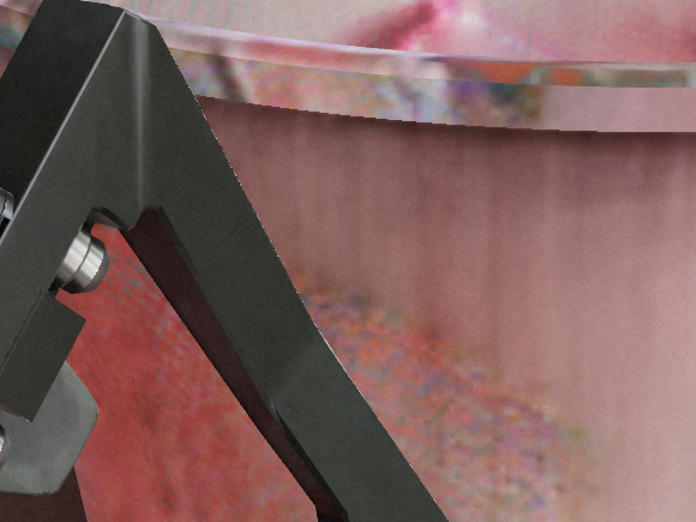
The distance between the lens and the spot at (187, 463) is 0.675 meters.
The difference in camera distance, the spot at (591, 7) minus the spot at (605, 112), is 0.226 meters.
The image puts the spot at (336, 429) at a depth of 0.435 meters.
Of the two, the spot at (240, 119) and the spot at (328, 447), the one nearest the camera is the spot at (328, 447).
